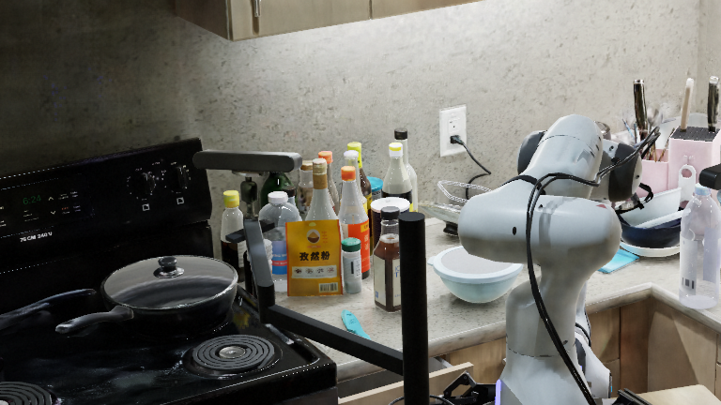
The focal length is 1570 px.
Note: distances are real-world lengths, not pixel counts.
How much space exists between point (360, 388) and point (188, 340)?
15.97 inches

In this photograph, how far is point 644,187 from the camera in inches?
109.09

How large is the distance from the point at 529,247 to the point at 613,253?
0.481 ft

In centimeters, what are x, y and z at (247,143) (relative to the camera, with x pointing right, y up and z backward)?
(-24.8, 12.9, -343.9)

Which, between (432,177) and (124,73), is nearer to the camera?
(124,73)

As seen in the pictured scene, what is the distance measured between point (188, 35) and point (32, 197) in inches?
18.95

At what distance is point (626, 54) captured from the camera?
12.758 feet

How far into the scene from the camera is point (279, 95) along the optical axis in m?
3.443

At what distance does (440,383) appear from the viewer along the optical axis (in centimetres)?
304.3

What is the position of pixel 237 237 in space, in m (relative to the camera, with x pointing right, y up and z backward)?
(-0.201, -0.057, -2.554)

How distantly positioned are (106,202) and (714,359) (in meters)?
1.284

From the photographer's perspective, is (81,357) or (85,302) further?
(85,302)

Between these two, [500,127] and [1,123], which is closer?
[1,123]

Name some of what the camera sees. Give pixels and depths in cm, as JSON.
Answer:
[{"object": "upright black handled knife", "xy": [711, 109], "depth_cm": 350.5}, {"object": "yellow seasoning packet", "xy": [306, 265], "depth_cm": 330.3}, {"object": "small spice jar", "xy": [348, 266], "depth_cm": 330.4}, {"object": "glass pan lid", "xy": [166, 279], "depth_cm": 306.0}, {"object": "black pan", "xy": [166, 322], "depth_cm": 298.8}, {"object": "soy sauce bottle", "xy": [397, 177], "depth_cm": 347.4}]

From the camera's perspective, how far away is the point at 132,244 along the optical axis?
3.250 metres

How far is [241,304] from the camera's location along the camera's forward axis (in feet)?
10.414

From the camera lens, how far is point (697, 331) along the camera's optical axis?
3.246 meters

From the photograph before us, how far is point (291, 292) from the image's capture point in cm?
332.0
